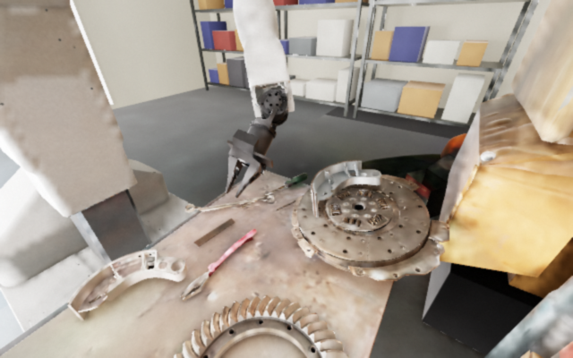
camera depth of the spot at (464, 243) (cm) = 59.0
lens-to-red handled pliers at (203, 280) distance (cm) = 50.8
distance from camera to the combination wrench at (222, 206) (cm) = 71.5
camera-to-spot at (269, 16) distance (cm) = 56.3
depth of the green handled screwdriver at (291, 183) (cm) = 79.5
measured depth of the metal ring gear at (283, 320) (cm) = 41.6
